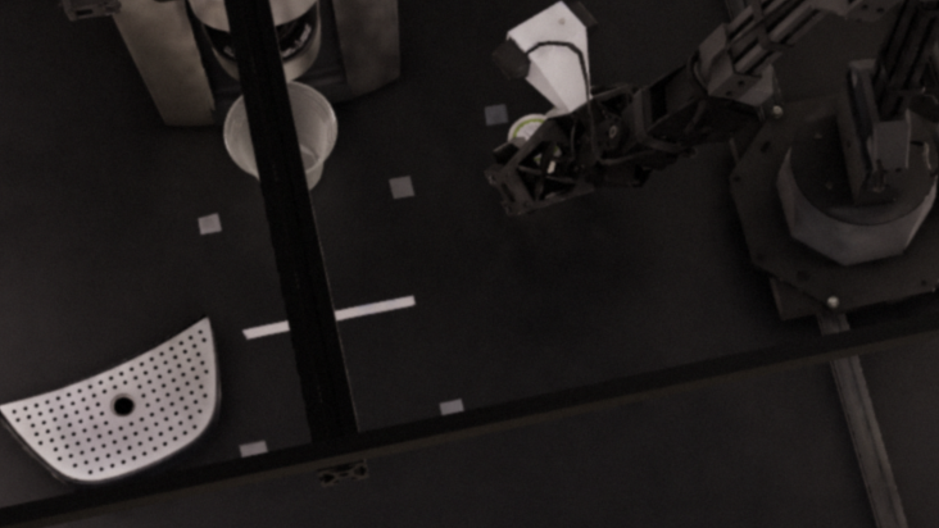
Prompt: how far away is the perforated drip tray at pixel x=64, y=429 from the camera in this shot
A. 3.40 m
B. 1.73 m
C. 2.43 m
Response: B.

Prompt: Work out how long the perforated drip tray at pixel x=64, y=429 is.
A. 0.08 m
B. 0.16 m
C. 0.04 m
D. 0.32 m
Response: B.

